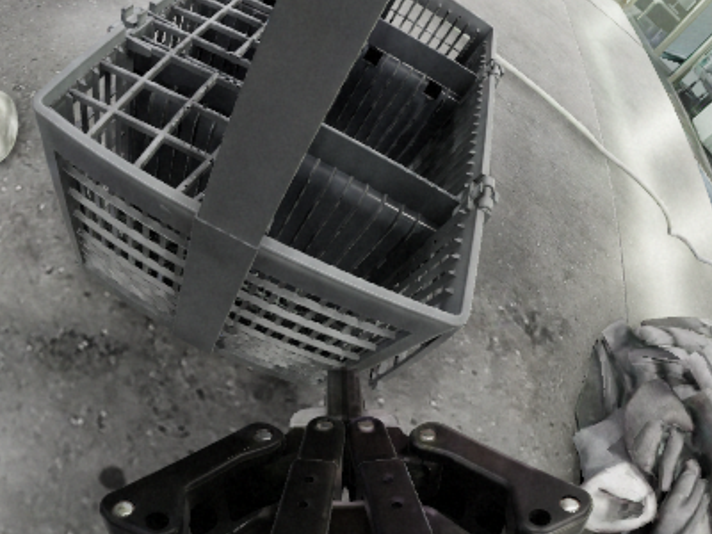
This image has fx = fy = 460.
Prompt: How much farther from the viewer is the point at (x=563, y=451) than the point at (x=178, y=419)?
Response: Approximately 3.3 in.

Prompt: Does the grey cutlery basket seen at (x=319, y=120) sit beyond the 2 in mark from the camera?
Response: Yep.

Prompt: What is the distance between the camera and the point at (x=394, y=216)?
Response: Approximately 7.1 in.

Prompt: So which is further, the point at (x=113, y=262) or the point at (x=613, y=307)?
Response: The point at (x=613, y=307).

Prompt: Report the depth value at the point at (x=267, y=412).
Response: Approximately 8.5 in.

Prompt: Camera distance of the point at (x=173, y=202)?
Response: Approximately 4.4 in.

